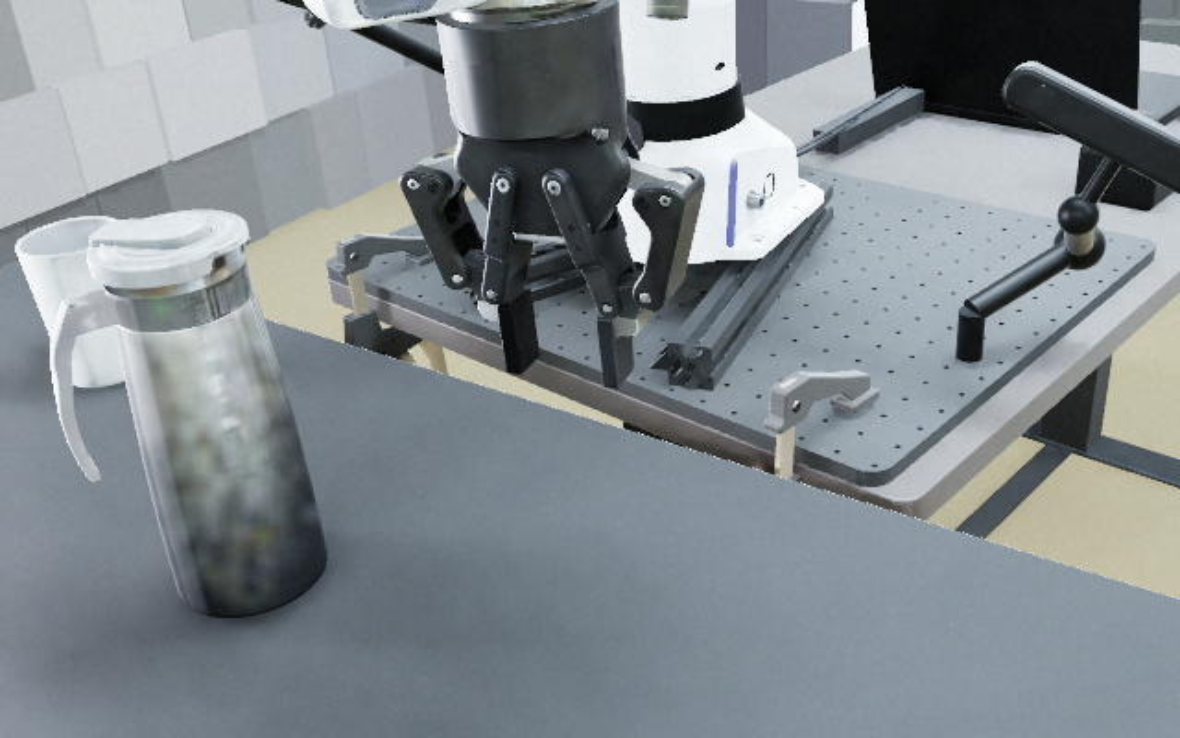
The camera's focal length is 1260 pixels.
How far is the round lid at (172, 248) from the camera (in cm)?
66.8
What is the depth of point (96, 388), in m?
1.06
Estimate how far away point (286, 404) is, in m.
0.76
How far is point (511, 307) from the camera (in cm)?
58.0
